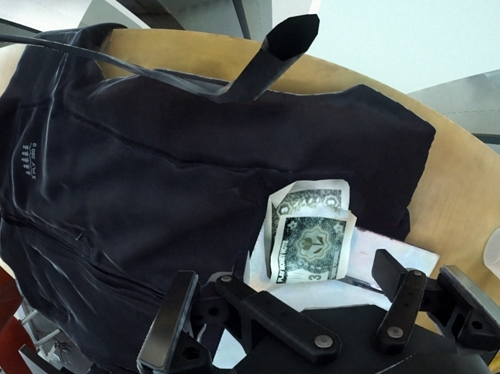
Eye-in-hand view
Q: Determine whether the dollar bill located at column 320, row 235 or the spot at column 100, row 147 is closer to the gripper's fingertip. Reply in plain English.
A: Considering the dollar bill located at column 320, row 235 and the spot at column 100, row 147, the one nearest the gripper tips turns out to be the dollar bill located at column 320, row 235.
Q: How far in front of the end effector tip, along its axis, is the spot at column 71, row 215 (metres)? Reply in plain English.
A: Along the gripper's pointing direction, the spot at column 71, row 215 lies ahead of the fingertips by 0.036 m.
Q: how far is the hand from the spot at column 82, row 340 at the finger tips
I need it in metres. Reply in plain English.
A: The spot at column 82, row 340 sits 0.365 m from the gripper's fingertips.
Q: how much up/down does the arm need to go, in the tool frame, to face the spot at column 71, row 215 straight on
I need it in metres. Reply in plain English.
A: Viewed through the wrist-mounted camera, the spot at column 71, row 215 is displaced vertically from the gripper's boresight by 0.014 m up.
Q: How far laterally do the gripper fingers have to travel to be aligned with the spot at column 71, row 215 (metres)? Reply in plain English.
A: Seen from the wrist camera, the spot at column 71, row 215 is offset from the fingertips by 0.251 m to the left.
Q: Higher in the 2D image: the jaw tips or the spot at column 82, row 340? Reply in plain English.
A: The jaw tips are higher in the 2D image.
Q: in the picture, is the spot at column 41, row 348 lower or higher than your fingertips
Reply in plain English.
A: The spot at column 41, row 348 is lower in the picture.
